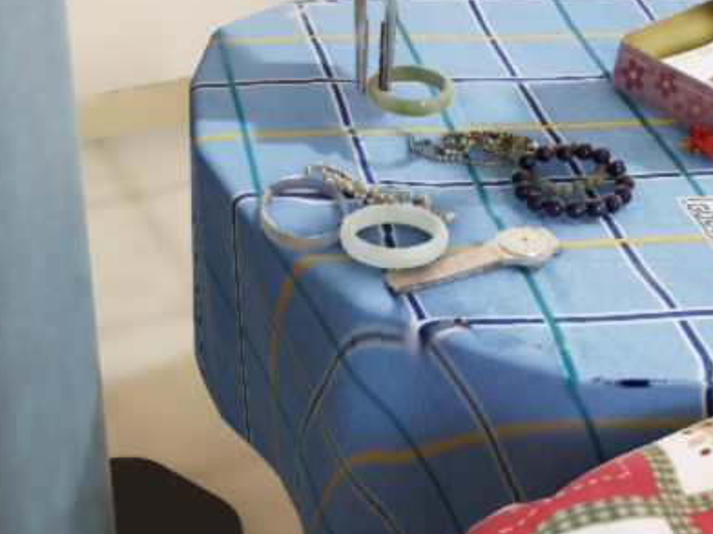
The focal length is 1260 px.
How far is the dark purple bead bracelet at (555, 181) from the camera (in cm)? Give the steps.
Actual span ≈ 8.9 cm
Endpoints: (512, 184), (634, 178)
Span in pixels = sqrt((634 - 512)^2 + (184 - 178)^2) = 122 px
Depth = focal length * actual span / span in pixels = 1260 * 8.9 / 122 = 91.9 cm
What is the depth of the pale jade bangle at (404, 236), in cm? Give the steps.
Actual span ≈ 7.2 cm
Endpoints: (341, 236), (448, 236)
Span in pixels = 448 - 341 = 107 px
Depth = focal length * actual span / span in pixels = 1260 * 7.2 / 107 = 84.8 cm
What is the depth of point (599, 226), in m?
0.886
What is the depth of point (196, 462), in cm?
153.6
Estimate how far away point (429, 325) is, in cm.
79.3
